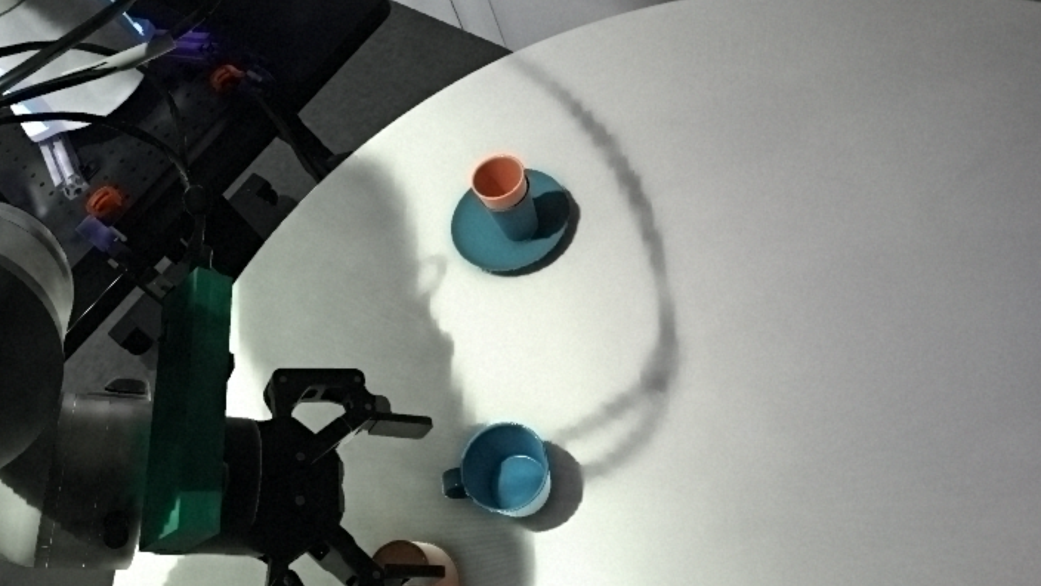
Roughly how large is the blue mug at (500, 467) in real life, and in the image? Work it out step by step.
Physical size ≈ 5.8 cm
Opposite edges: (487, 510), (515, 423)
Apparent size = sqrt((515 - 487)^2 + (510 - 423)^2) = 91 px
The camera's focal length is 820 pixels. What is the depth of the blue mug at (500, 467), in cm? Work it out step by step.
Distance = focal length * physical size / apparent size = 820 * 5.8 / 91 = 52.3 cm
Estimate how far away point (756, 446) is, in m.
0.522
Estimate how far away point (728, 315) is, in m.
0.574
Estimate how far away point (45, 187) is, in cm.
91.6
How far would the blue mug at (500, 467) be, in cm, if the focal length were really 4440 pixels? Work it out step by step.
Distance = focal length * physical size / apparent size = 4440 * 5.8 / 91 = 283.0 cm
